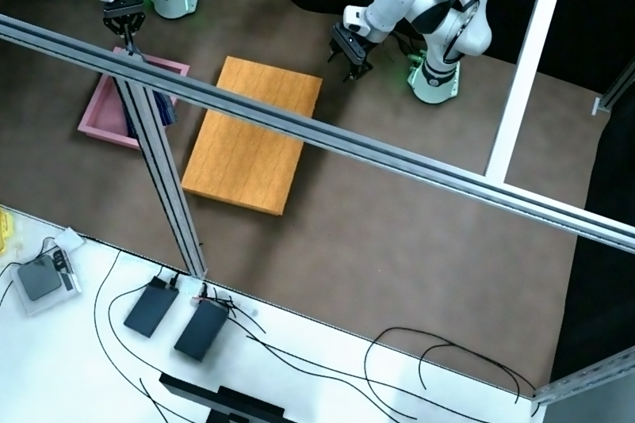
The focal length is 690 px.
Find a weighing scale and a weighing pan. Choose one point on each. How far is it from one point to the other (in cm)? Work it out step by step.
Weighing scale: pixel (60, 295), depth ≈ 227.3 cm
Weighing pan: pixel (47, 280), depth ≈ 227.7 cm
Offset across the image ≈ 6.6 cm
Depth offset = 227.7 - 227.3 = 0.4 cm
Straight-line distance = sqrt(offset across the image^2 + depth offset^2) = sqrt(6.6^2 + 0.4^2) = 6.6 cm
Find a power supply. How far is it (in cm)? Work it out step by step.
Location: (141, 317)
Edges: (135, 331), (167, 282)
Apparent span = sqrt((167 - 135)^2 + (331 - 282)^2) = 59 px
Actual span ≈ 18.9 cm
Distance from the camera = focal length * actual span / apparent span = 690 * 18.9 / 59 = 221.0 cm
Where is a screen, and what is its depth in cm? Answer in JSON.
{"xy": [252, 417], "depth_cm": 190.0}
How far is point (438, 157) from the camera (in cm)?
248.8
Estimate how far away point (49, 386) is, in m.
2.202
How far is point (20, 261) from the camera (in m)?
2.345
